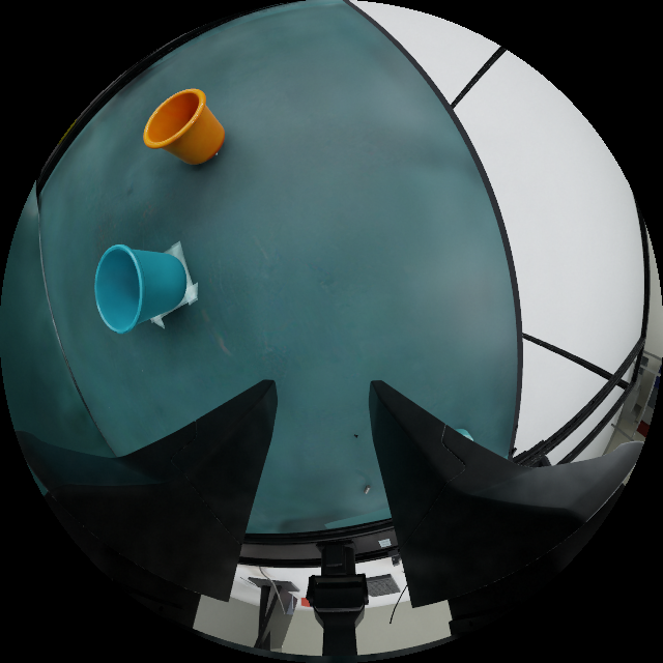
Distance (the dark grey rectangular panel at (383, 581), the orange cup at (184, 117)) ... 1.074 metres
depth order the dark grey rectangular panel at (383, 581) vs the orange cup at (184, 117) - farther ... the dark grey rectangular panel
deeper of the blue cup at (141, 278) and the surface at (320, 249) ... the surface at (320, 249)
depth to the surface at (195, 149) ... 0.122 metres
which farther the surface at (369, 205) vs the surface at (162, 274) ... the surface at (369, 205)
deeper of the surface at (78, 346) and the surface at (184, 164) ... the surface at (78, 346)
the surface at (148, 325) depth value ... 0.193 metres
